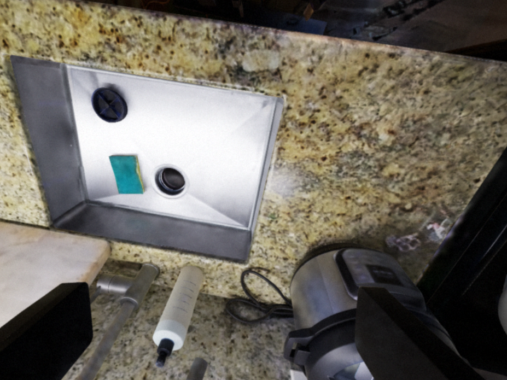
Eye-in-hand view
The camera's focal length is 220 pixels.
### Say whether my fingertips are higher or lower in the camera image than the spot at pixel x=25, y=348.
higher

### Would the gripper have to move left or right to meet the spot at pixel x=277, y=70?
right

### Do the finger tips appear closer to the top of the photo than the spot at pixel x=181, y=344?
yes

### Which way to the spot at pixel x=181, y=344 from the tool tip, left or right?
left

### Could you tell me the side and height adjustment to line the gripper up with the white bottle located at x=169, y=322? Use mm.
120mm left, 260mm down

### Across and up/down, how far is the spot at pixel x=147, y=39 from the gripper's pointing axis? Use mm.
141mm left, 253mm up

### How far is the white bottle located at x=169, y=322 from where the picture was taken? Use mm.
433mm

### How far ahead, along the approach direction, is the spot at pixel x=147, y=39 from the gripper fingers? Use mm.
329mm

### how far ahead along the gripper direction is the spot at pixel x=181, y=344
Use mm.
305mm

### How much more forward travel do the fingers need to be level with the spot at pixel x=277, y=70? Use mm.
322mm

